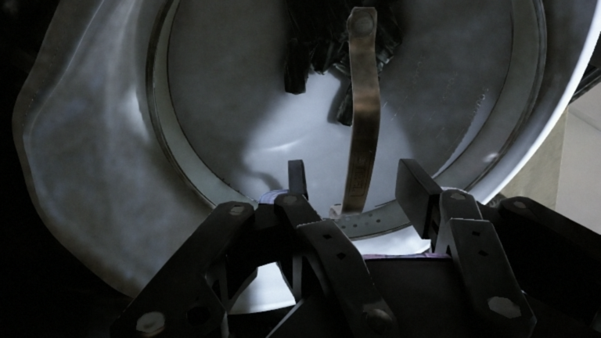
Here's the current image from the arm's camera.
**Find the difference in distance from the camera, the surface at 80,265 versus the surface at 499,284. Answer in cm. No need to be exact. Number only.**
11

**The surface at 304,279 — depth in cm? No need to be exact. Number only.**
10

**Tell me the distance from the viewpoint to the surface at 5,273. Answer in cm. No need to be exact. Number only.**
17

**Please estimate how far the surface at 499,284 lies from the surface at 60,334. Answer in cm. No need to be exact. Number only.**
20

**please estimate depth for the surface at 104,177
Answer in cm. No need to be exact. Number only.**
16

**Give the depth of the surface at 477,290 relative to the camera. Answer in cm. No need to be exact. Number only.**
8

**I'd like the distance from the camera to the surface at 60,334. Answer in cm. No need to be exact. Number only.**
18

